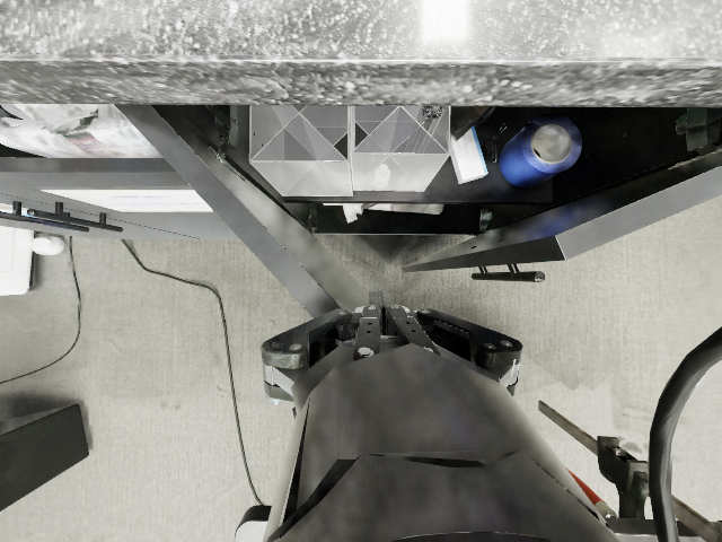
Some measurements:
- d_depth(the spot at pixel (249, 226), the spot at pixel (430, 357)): 4.3 inches
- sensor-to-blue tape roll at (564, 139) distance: 17.9 inches
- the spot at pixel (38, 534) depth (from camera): 38.6 inches
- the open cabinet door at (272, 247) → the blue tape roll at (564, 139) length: 22.6 inches
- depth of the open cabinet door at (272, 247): 6.8 inches
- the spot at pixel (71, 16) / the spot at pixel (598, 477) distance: 66.8 inches
